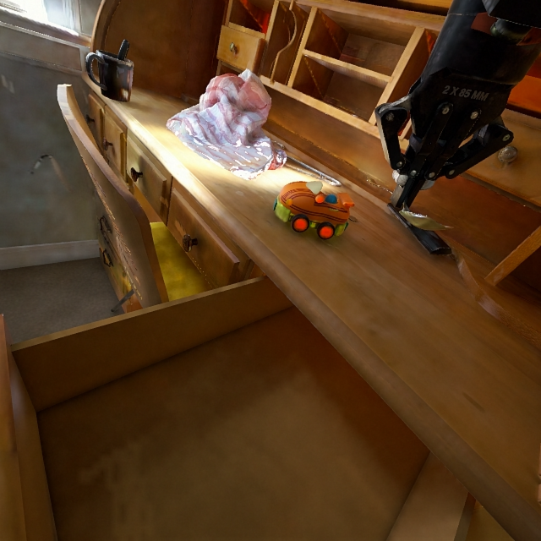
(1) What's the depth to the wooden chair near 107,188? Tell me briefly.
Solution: Around 298 mm.
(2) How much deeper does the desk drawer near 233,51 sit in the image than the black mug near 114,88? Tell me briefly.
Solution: Around 160 mm, I think.
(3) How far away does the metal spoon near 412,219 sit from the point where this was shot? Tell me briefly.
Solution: Roughly 252 mm.
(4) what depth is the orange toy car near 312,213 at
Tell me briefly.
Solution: 392 mm from the camera.
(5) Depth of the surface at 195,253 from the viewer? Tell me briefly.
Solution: 466 mm or so.
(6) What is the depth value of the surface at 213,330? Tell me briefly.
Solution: It's roughly 381 mm from the lens.
